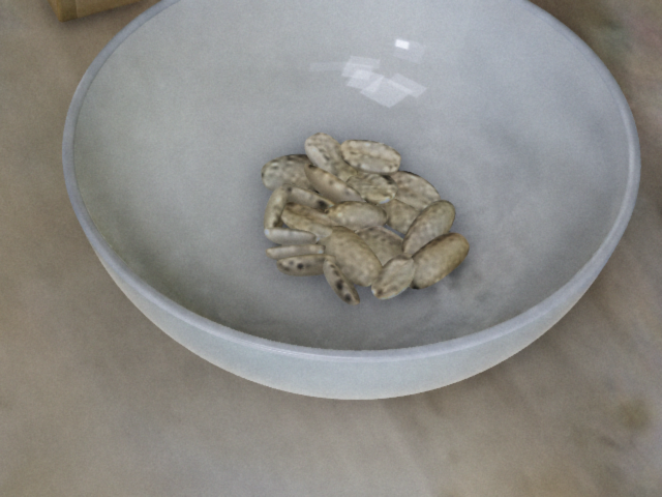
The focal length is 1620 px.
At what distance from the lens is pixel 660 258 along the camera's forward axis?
0.44 m

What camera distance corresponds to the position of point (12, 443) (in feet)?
1.31

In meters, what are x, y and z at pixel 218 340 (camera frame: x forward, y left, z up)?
(0.358, 0.025, -0.020)

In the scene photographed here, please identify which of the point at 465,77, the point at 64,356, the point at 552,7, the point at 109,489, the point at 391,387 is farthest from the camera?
the point at 552,7

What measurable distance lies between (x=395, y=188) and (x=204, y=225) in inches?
2.08

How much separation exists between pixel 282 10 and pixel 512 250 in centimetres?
9.3

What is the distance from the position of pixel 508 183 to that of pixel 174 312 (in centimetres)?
12.0

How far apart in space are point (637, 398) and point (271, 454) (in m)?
0.10

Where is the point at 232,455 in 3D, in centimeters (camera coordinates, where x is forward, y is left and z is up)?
(39.8, 2.4, -5.1)

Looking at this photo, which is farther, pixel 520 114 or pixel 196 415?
pixel 520 114

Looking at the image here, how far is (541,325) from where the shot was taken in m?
0.37

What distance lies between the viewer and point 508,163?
17.41 inches

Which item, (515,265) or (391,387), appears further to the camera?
(515,265)

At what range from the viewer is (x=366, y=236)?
0.43 metres

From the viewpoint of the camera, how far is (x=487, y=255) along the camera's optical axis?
42.9 centimetres

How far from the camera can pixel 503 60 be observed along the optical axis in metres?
0.44

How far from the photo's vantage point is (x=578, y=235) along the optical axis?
410mm

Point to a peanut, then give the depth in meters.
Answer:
(277, 196), 0.438 meters
